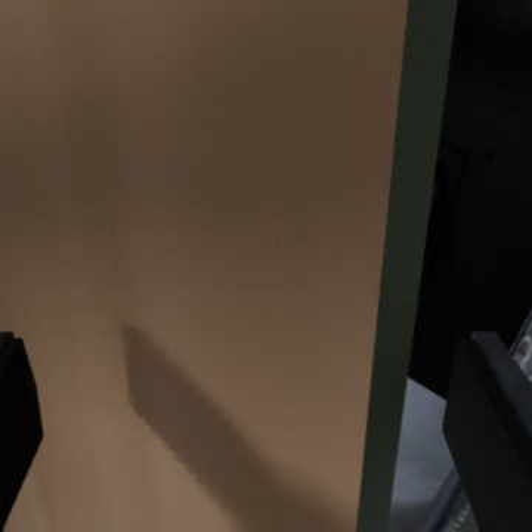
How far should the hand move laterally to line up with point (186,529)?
Left: 1.5 centimeters

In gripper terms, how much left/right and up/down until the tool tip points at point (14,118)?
Left: 5.0 centimeters, up: 4.3 centimeters

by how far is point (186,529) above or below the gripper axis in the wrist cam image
Down: 5.4 centimeters

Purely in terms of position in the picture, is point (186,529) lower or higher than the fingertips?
Lower

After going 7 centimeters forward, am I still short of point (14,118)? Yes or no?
No

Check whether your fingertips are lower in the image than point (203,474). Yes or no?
No

